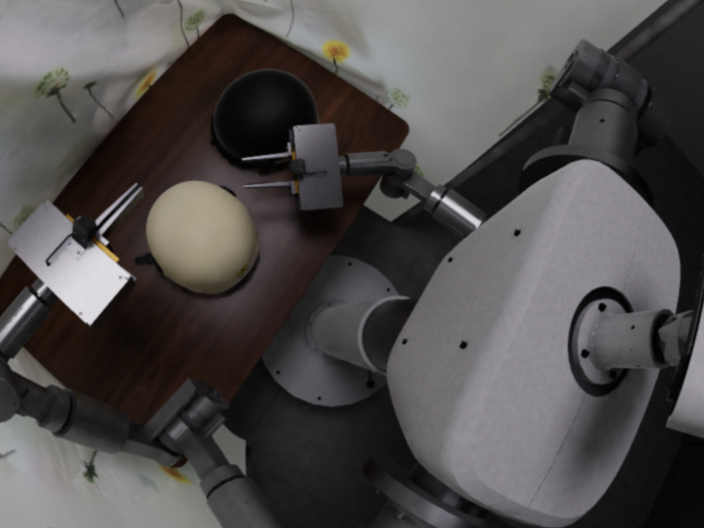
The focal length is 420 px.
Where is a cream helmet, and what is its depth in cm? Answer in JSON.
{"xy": [223, 236], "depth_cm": 76.4}
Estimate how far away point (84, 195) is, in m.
0.885
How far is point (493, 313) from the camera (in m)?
0.294
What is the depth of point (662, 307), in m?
0.291
